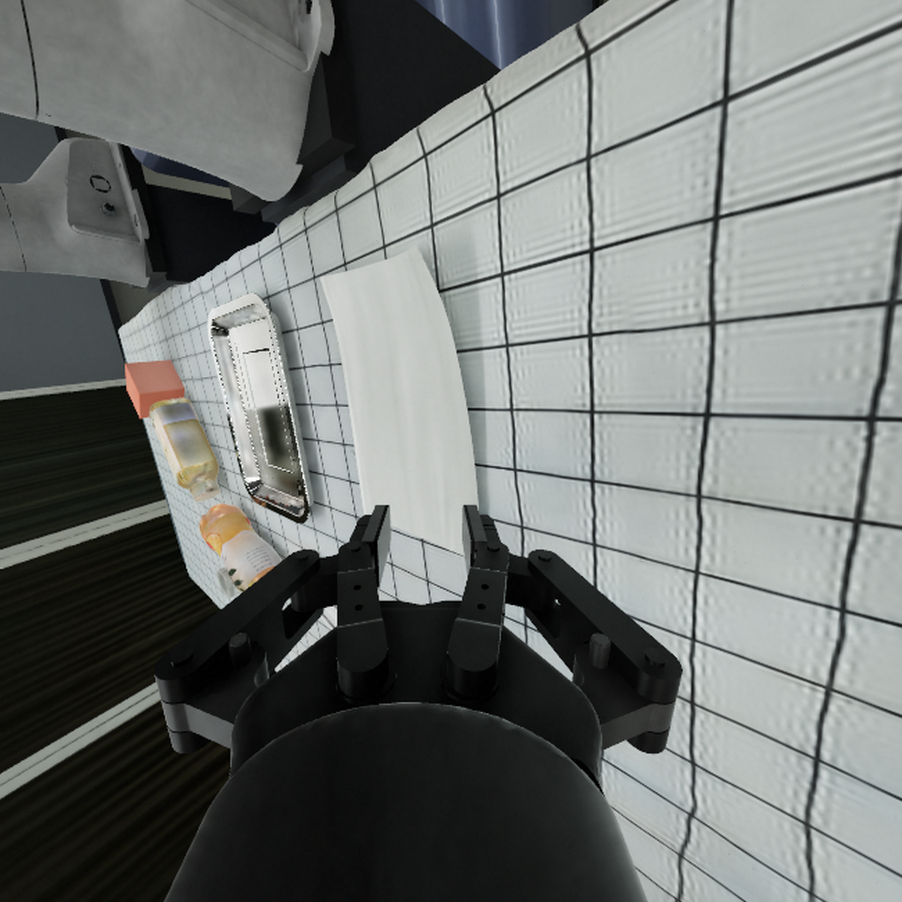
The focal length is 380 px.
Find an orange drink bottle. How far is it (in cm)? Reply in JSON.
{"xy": [226, 519], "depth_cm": 57.1}
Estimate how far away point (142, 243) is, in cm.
57.5
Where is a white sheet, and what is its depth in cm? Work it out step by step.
Pixel: (426, 475)
Opposite edges: (379, 262), (430, 540)
Span in pixels = √((430 - 379)² + (540 - 262)²) = 283 px
Real span ≈ 21.5 cm
Distance from the camera = focal length × real span / span in pixels = 380 × 21.5 / 283 = 28.9 cm
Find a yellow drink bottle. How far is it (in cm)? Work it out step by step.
Pixel: (193, 462)
Opposite edges: (166, 399), (201, 482)
Span in pixels = √((201 - 166)² + (482 - 399)²) = 90 px
Real span ≈ 15.5 cm
Distance from the camera = focal length × real span / span in pixels = 380 × 15.5 / 90 = 65.4 cm
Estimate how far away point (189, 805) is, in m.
0.892
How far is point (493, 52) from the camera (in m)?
0.503
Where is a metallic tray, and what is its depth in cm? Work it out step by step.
Pixel: (253, 325)
Opposite edges: (237, 298), (280, 514)
Span in pixels = √((280 - 237)² + (514 - 298)²) = 220 px
Real span ≈ 25.4 cm
Distance from the camera = focal length × real span / span in pixels = 380 × 25.4 / 220 = 43.9 cm
